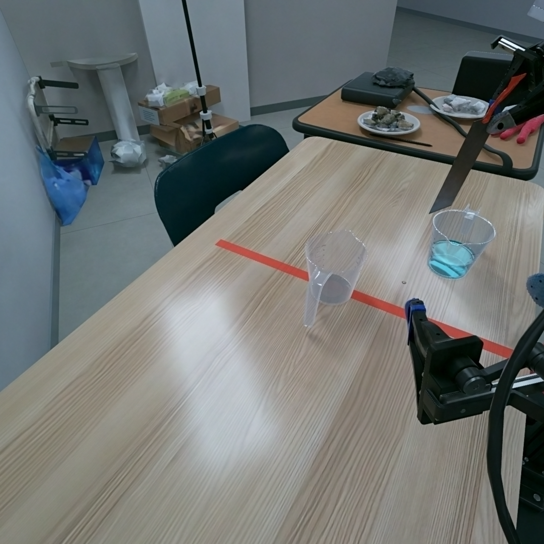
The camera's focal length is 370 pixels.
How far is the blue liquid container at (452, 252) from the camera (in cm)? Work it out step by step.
True size ≈ 12.8 cm
Opposite edges: (430, 271), (476, 211)
Size in pixels = sqrt((476 - 430)^2 + (271 - 211)^2) = 76 px
Distance from the camera = focal length * true size / size in pixels = 370 * 12.8 / 76 = 62.3 cm
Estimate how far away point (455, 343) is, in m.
0.196
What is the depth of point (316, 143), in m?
1.024
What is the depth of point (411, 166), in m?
0.914
